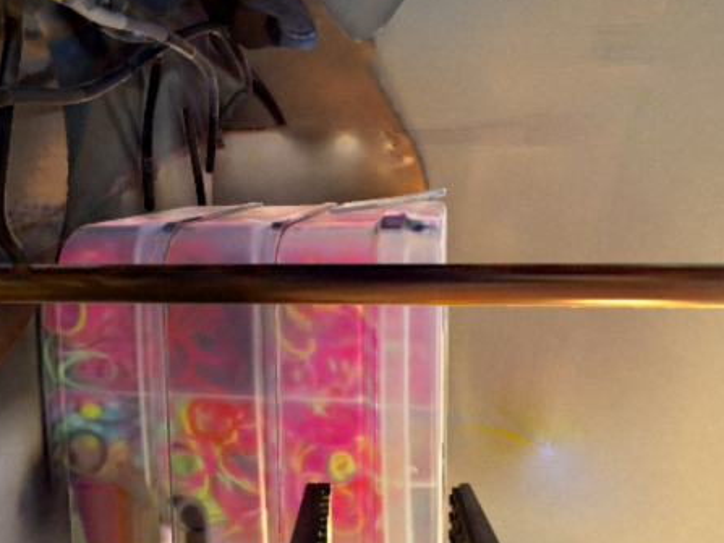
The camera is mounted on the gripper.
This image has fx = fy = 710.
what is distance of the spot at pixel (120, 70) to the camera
250mm
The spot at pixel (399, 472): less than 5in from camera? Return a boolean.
false
